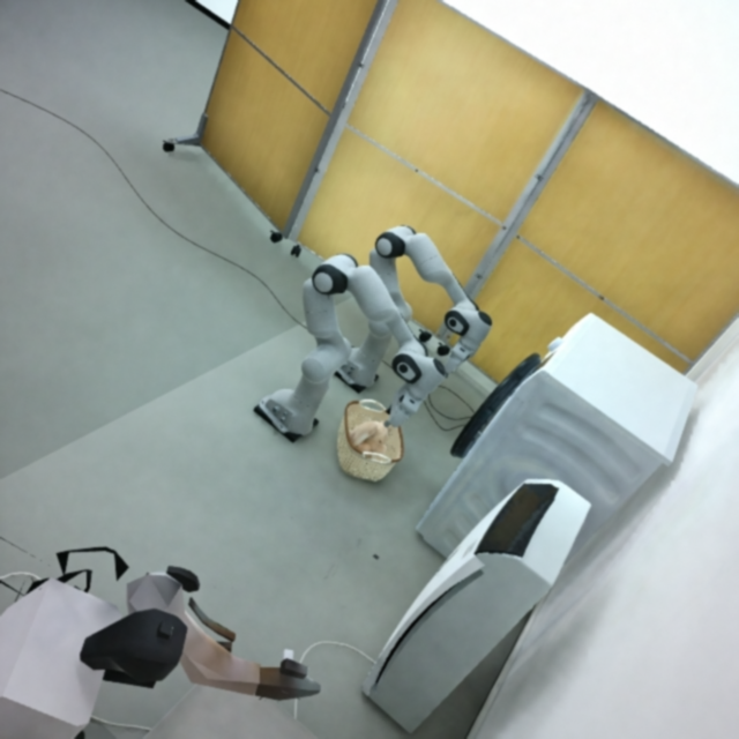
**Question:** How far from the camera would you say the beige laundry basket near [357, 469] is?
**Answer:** 2.70 meters

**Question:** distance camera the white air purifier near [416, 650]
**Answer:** 1.91 meters

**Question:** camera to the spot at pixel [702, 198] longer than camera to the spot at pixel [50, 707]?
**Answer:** yep

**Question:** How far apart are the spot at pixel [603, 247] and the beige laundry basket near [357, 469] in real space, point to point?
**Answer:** 1.39 meters

